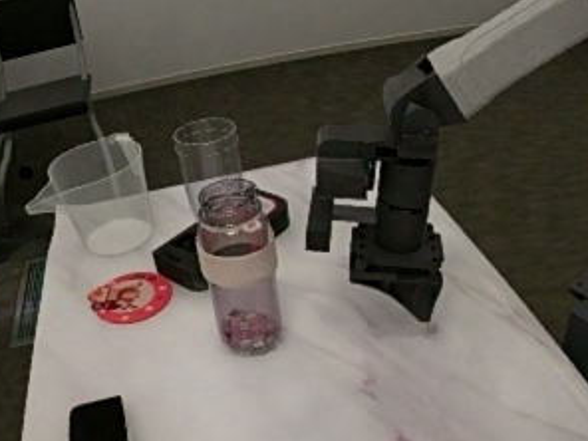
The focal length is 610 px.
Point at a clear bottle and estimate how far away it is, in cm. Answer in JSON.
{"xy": [229, 209], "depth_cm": 61.9}
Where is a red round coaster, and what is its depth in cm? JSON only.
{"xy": [122, 291], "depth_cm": 84.9}
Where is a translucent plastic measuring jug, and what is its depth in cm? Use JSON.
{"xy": [112, 179], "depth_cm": 85.9}
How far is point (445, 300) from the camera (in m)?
0.748
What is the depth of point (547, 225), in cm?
203.2
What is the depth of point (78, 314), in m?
0.817
